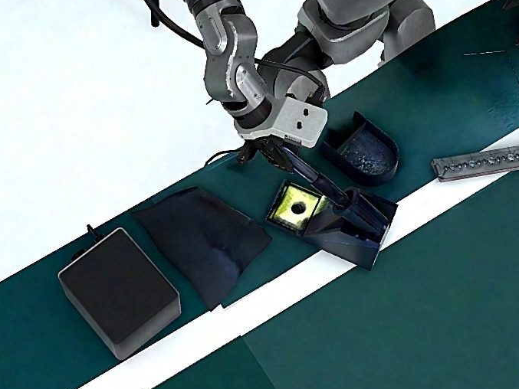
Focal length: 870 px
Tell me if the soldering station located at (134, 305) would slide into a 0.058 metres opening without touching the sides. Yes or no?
No
